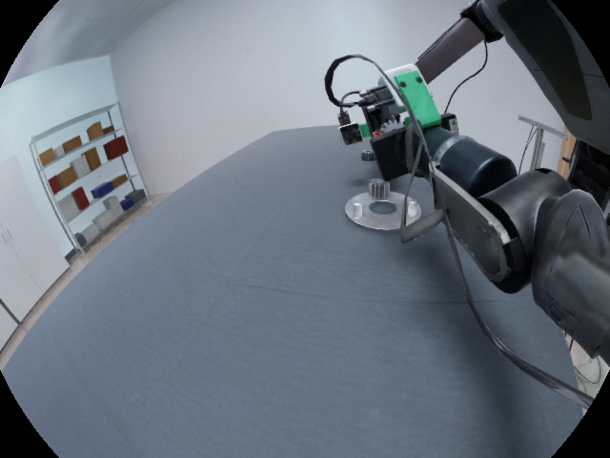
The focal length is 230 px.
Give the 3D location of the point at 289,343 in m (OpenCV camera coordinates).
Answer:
(-0.016, 0.115, 0.214)

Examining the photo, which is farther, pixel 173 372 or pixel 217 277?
pixel 217 277

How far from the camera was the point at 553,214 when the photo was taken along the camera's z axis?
0.058 meters

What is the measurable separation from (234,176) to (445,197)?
65.4 cm

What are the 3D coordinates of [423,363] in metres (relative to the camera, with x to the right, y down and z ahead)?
(0.109, 0.123, 0.169)

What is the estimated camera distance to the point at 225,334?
229mm

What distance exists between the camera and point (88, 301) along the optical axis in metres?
0.282

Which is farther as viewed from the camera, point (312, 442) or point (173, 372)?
point (173, 372)

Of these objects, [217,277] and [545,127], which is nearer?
[217,277]

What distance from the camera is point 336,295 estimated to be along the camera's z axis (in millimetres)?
258

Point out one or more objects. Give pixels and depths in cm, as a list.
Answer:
- silver carrier plate (388, 224): 34.5 cm
- metal gear (376, 192): 41.7 cm

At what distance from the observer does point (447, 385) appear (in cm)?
14.3

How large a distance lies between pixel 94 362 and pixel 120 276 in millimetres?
192

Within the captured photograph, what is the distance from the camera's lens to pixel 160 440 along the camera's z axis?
0.394 ft

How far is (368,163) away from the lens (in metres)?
0.616

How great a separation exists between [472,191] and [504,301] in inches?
7.15

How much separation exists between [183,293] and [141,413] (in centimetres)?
17.9

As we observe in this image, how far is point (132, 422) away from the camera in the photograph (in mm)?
129
